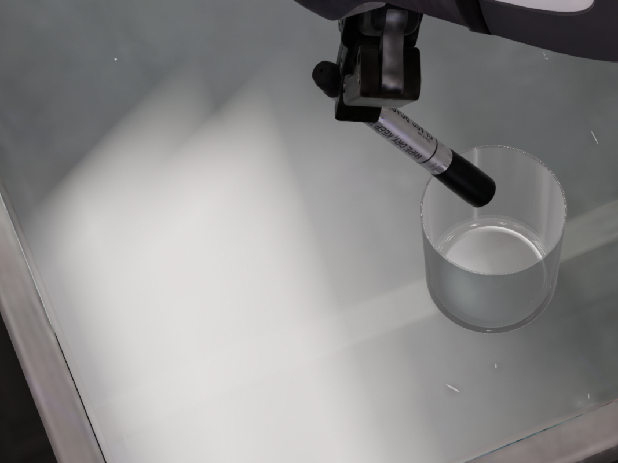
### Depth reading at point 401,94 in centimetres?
96.7 centimeters

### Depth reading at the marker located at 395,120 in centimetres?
108.4 centimeters

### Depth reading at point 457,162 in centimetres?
111.8 centimeters

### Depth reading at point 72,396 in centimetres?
127.6 centimeters

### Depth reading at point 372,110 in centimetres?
106.3 centimeters

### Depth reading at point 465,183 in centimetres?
112.5 centimeters

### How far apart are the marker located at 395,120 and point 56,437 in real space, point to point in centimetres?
31.4 centimeters

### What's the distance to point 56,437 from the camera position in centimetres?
126.5 centimeters

